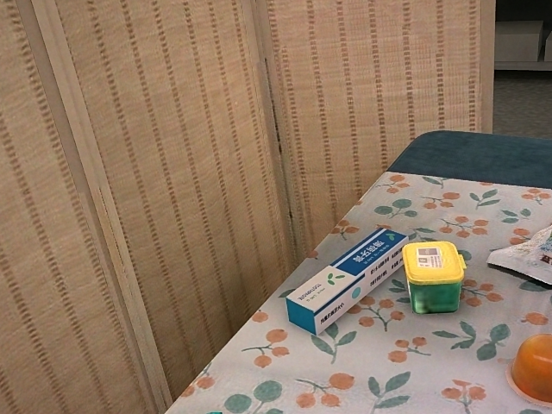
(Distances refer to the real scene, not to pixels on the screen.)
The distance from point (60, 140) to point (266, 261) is 0.659 m.
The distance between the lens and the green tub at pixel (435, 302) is 0.789 m.
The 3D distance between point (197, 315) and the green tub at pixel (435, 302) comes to 0.707 m.
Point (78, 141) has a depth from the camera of 1.037 m.
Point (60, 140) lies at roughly 1.014 m from the camera.
